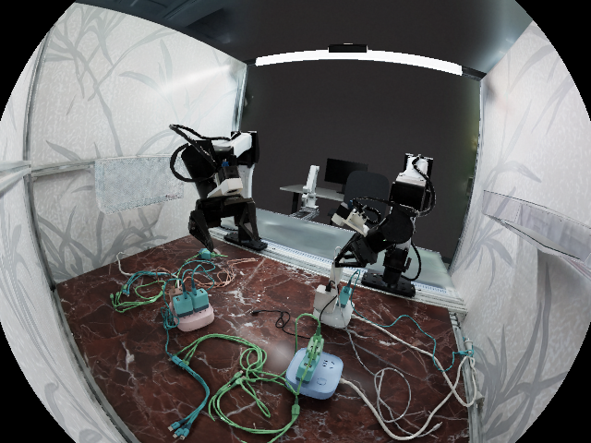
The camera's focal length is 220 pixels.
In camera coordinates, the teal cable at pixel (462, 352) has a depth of 368 mm.
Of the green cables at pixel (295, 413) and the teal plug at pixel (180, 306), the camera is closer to the green cables.
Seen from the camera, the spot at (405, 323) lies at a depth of 506 mm.
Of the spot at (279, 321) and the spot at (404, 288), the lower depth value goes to the spot at (279, 321).
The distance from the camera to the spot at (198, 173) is 402 mm.
